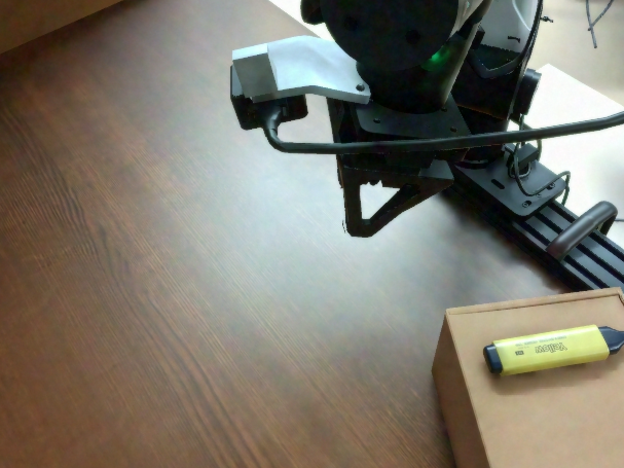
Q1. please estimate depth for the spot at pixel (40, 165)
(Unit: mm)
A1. 725 mm

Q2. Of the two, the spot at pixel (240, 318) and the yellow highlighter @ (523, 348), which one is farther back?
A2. the spot at pixel (240, 318)

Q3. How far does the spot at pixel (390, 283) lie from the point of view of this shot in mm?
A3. 608 mm

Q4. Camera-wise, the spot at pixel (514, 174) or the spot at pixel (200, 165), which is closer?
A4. the spot at pixel (514, 174)

